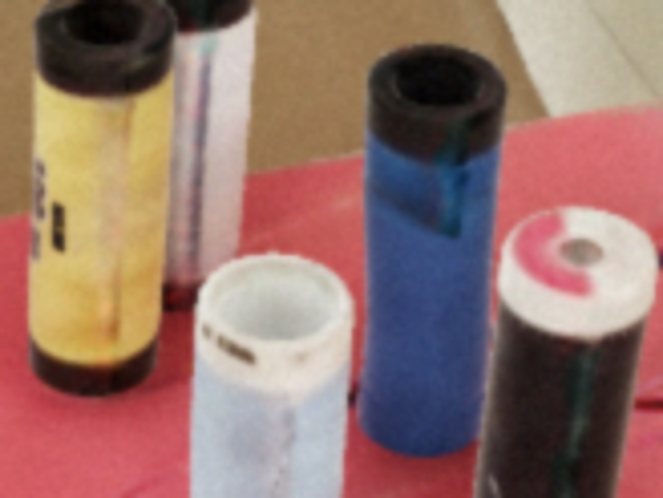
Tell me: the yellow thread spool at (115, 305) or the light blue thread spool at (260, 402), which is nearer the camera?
The light blue thread spool
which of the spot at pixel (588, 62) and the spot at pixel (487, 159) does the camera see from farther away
The spot at pixel (588, 62)
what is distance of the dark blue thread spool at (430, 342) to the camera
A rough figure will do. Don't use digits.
Thirty-eight centimetres
